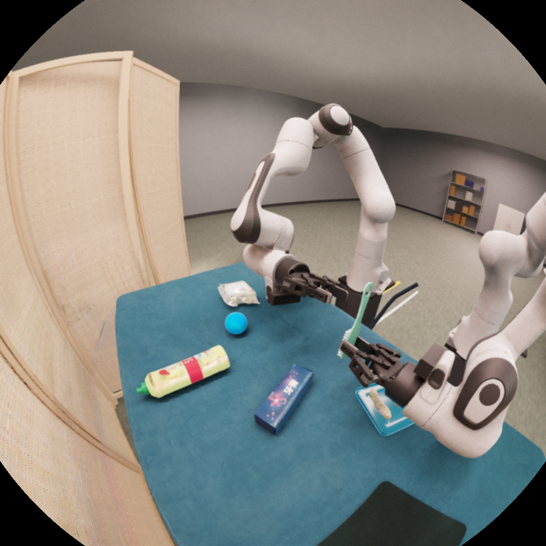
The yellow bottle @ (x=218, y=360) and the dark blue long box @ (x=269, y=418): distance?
about 7 inches
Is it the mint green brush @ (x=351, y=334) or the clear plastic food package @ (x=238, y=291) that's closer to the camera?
the mint green brush
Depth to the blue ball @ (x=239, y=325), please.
about 24 inches
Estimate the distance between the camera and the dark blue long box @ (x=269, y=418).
about 15 inches
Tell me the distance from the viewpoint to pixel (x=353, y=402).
about 17 inches
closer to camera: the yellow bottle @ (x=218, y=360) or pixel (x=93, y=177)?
the yellow bottle @ (x=218, y=360)
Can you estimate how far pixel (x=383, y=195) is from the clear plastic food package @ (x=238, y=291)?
about 22 inches
